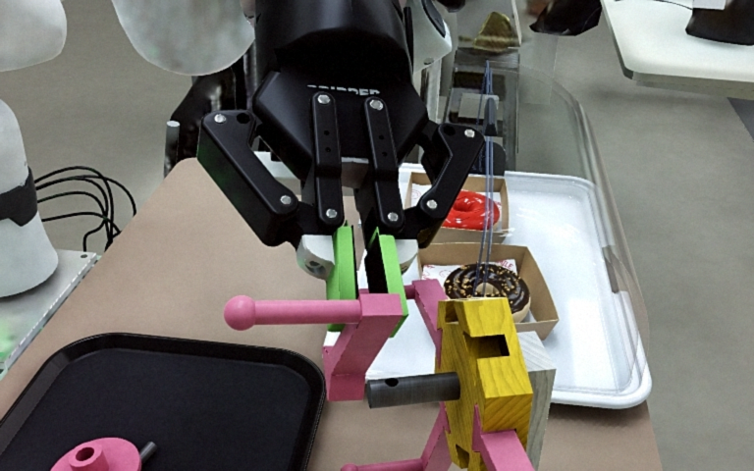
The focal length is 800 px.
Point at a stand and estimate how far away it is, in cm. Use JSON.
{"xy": [497, 380], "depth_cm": 35.5}
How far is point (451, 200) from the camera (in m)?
0.352
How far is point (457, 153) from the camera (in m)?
0.366
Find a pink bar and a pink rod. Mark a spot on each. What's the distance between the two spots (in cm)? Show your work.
Pink bar: pixel (508, 458), depth ≈ 34.4 cm
Pink rod: pixel (364, 336), depth ≈ 31.8 cm
Offset in the image plane ≈ 8.3 cm
Depth offset = 34.4 − 31.8 = 2.6 cm
Total distance = √(offset in the image plane² + depth offset²) = √(8.3² + 2.6²) = 8.7 cm
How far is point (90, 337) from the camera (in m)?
0.783
